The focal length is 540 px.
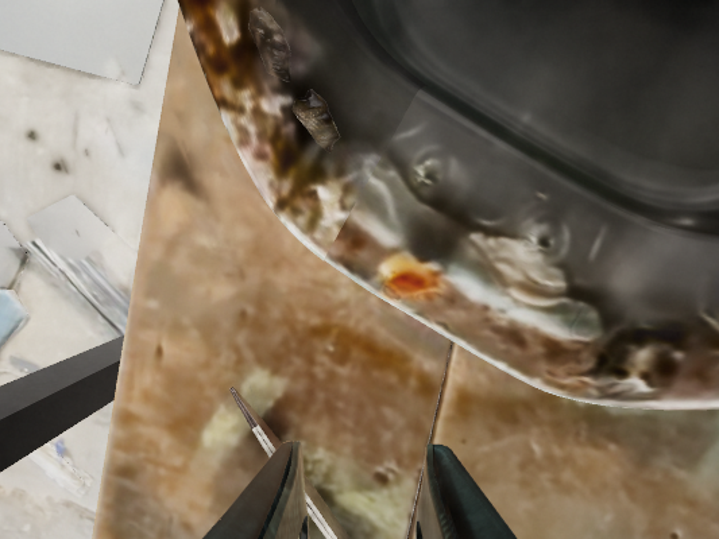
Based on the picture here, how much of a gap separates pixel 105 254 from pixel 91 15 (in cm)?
48.0

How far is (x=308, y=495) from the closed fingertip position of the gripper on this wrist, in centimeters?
18.0

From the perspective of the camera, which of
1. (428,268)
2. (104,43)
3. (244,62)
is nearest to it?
(244,62)

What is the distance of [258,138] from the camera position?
6.27 inches

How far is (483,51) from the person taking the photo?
0.598 feet

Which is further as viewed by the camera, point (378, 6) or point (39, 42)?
point (39, 42)

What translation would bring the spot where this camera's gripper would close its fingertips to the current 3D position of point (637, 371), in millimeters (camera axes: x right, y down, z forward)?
(80, -7, 63)

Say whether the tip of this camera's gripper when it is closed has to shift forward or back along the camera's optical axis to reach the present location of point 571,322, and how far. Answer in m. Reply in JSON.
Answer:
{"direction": "forward", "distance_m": 0.071}

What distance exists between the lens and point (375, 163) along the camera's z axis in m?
0.167

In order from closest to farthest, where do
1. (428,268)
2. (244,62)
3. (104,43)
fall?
(244,62), (428,268), (104,43)

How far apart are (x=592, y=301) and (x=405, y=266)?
2.26 inches

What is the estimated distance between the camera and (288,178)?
16.5 cm

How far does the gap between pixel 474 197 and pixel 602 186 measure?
44 mm

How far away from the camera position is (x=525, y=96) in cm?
18.1

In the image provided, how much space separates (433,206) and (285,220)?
47 millimetres

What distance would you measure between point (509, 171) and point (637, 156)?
48 mm

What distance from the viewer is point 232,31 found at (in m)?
0.146

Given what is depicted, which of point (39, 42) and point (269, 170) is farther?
point (39, 42)

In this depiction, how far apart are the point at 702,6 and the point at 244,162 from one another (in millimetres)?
161

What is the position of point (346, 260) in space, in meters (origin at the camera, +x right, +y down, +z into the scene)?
(-0.004, -0.003, 0.175)

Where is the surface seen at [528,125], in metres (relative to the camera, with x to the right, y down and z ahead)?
(0.056, -0.048, 0.180)

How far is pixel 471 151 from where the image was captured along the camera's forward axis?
0.168 metres

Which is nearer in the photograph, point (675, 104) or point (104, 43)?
point (675, 104)

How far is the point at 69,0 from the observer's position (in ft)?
3.497

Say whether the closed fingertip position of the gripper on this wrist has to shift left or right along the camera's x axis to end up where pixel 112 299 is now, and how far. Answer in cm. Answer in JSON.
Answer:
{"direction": "left", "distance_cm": 50.7}

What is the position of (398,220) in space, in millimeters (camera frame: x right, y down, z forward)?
(12, -15, 169)

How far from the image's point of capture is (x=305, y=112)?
0.152 meters
